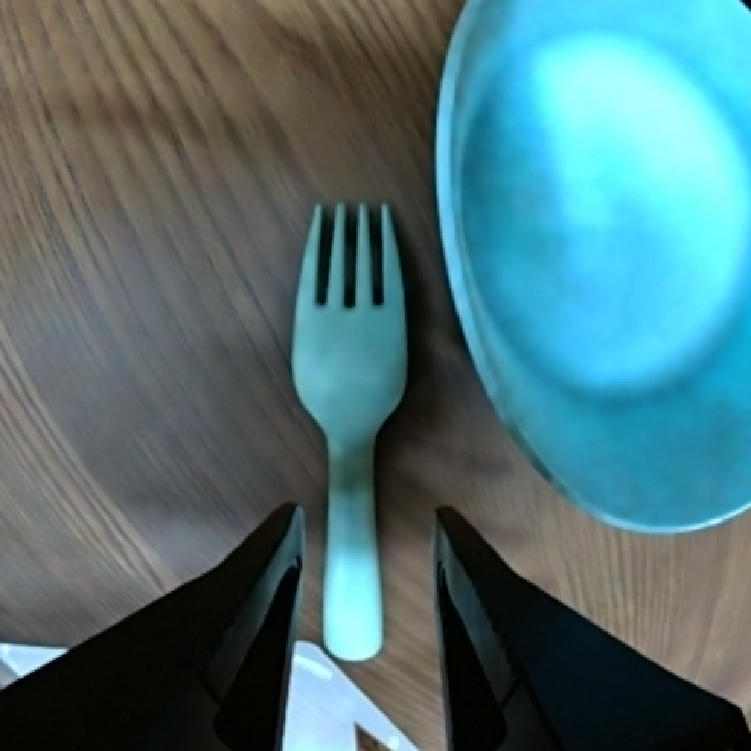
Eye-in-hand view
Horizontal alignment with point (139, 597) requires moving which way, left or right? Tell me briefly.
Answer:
Pretty sure it's left.
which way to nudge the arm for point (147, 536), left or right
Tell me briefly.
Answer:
From what I can see, left.
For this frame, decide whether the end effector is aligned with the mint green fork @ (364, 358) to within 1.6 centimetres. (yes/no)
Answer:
No
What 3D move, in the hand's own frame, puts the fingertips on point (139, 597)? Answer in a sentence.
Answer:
Go 9.4 centimetres to the left, 6.3 centimetres down and 1.1 centimetres forward.
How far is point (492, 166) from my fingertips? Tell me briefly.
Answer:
Around 8.8 centimetres to point (492, 166).
